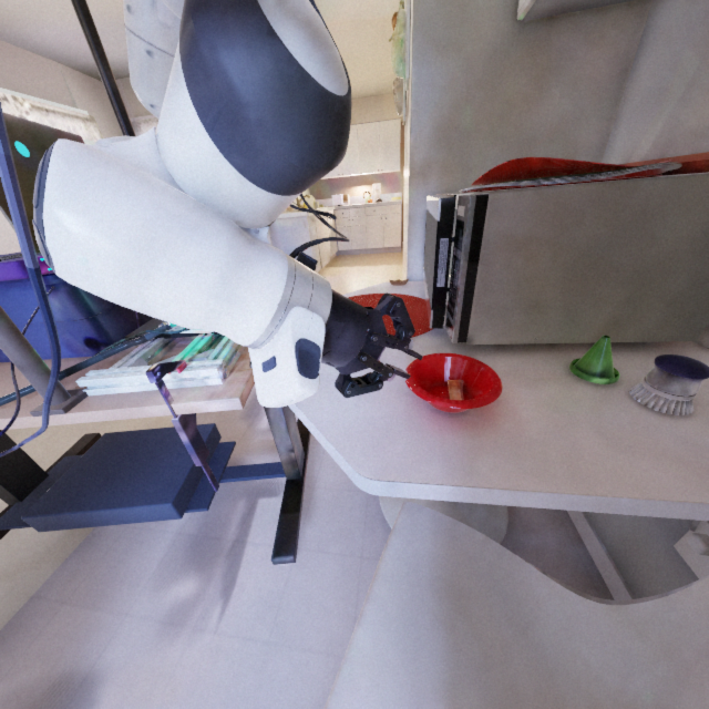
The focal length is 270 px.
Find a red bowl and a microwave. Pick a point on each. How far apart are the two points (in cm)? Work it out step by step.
Red bowl: pixel (434, 388), depth ≈ 48.7 cm
Microwave: pixel (568, 243), depth ≈ 45.4 cm
Difference in the image plane ≈ 33.3 cm
Depth difference = 48.7 - 45.4 = 3.3 cm
Distance = √(difference in the image plane² + depth difference²) = √(33.3² + 3.3²) = 33.5 cm
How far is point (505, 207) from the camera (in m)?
0.438
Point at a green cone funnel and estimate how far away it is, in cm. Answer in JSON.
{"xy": [596, 363], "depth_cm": 46.8}
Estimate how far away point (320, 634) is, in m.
0.738
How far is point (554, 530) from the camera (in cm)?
91.6
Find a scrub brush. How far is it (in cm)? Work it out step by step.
Location: (669, 377)
Opposite edges: (656, 410), (682, 355)
Size in pixels = √((682 - 656)² + (410 - 355)²) = 61 px
Actual size ≈ 8.9 cm
Distance from the camera = focal length · actual size / size in pixels = 270 · 8.9 / 61 = 39.4 cm
